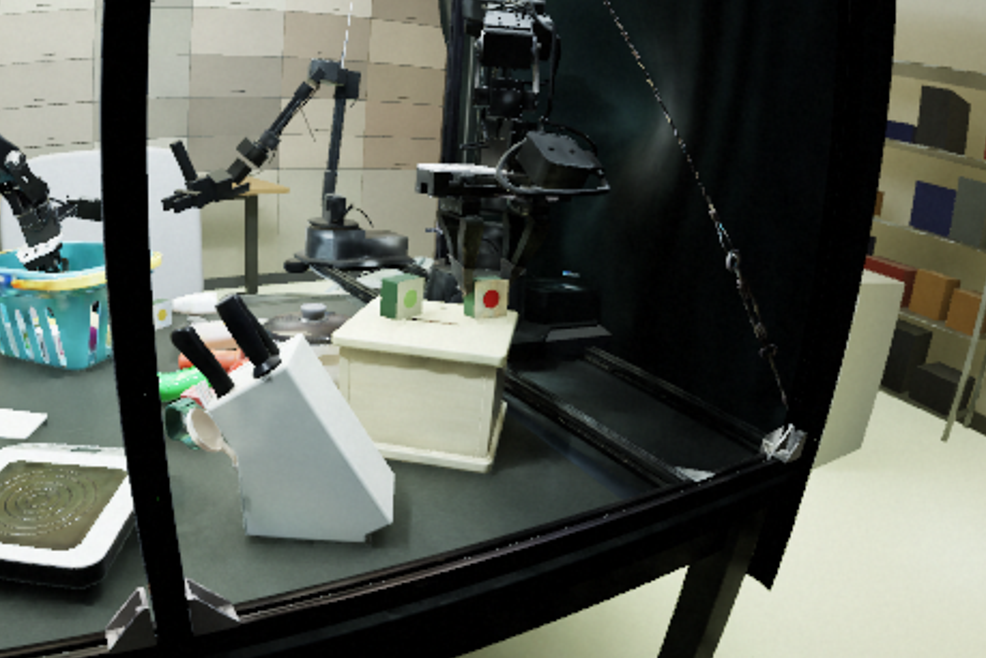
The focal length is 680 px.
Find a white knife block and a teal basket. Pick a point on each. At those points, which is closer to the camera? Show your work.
White knife block: pixel (280, 441), depth ≈ 44.7 cm
Teal basket: pixel (5, 284), depth ≈ 69.2 cm
Compare the depths: 44.7 < 69.2
Answer: white knife block
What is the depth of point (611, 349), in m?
0.911
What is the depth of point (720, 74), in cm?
63.0
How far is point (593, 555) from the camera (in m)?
0.491
